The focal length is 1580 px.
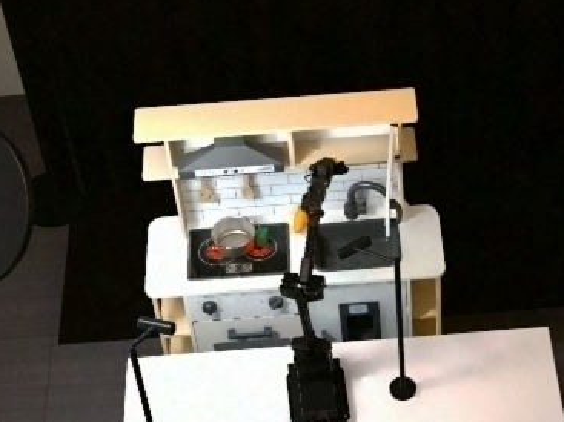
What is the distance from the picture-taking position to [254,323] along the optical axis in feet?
14.06

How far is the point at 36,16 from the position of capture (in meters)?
4.77

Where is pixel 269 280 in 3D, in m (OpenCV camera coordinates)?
(-0.033, 0.184, 4.190)

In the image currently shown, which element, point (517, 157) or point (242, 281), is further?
point (517, 157)

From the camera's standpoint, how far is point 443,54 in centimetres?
494.6

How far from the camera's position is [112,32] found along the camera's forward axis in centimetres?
483.2

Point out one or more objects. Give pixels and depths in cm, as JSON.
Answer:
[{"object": "silver pot", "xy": [229, 230], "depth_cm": 431.7}]

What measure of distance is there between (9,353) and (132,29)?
1054 millimetres

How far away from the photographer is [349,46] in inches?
195.02

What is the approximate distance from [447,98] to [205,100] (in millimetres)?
783

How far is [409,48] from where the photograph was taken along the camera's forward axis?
4.96m

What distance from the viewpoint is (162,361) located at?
4.18 m

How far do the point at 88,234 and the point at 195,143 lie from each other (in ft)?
3.55

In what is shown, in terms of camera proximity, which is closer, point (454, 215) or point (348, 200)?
point (348, 200)

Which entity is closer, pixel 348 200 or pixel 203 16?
pixel 348 200

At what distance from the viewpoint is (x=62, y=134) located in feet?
16.84

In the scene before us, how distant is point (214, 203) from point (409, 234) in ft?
1.77

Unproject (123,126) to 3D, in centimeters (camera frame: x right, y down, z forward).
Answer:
(-50.2, -26.8, 506.5)
